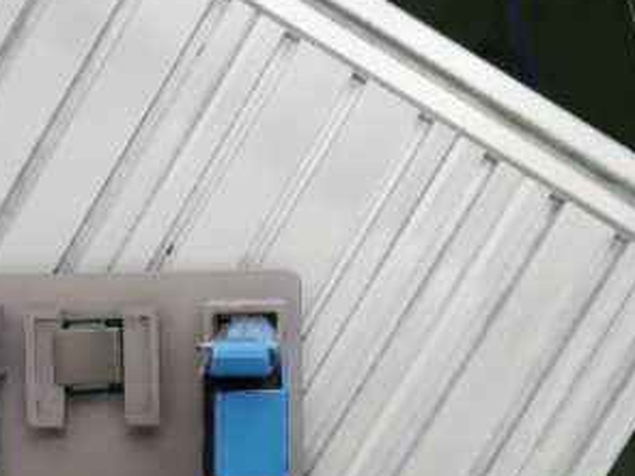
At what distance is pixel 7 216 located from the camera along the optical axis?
0.359m

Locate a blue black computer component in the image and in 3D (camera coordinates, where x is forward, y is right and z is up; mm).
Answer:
[255,423], at (199, -19, -54)

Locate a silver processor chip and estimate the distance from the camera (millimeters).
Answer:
(93, 356), 329 millimeters

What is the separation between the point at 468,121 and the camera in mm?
370

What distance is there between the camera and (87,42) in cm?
35.4

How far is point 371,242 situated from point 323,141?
0.060 m

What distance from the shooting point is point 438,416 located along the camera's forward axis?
1.192 feet

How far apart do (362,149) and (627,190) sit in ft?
0.477

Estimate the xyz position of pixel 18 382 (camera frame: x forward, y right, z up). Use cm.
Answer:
(33.7, -15.2, -7.3)

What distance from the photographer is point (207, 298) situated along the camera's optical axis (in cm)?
34.8

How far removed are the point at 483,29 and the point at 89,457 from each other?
1046 millimetres

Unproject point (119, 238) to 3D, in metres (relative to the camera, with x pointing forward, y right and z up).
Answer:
(0.351, -0.102, -0.001)

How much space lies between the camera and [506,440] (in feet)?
1.206

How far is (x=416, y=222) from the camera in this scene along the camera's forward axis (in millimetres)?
366

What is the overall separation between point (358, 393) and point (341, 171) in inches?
4.54

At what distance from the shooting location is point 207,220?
0.356 metres
